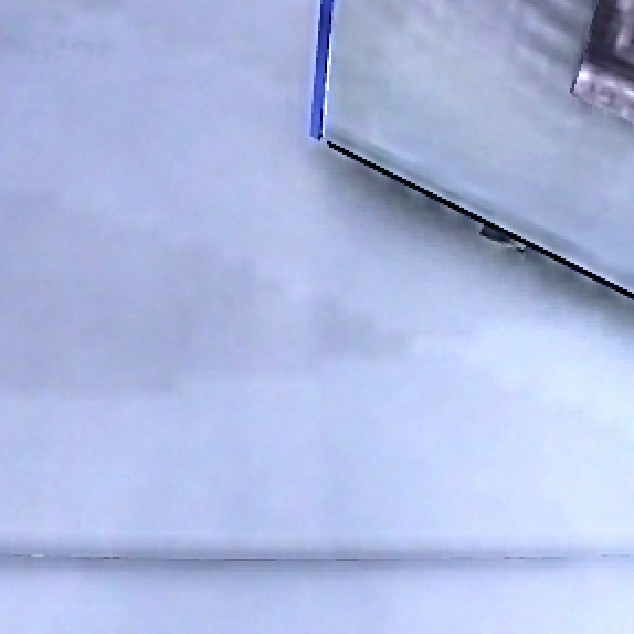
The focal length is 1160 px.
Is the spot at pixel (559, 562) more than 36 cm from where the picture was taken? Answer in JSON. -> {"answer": false}
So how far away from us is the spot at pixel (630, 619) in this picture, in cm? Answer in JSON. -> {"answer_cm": 19.0}
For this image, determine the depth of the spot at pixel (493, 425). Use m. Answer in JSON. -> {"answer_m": 0.205}
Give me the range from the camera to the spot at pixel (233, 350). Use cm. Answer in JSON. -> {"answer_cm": 21.2}
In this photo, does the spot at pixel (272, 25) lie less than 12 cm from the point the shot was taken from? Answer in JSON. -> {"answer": false}
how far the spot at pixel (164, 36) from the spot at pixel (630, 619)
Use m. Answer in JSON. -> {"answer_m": 0.152}
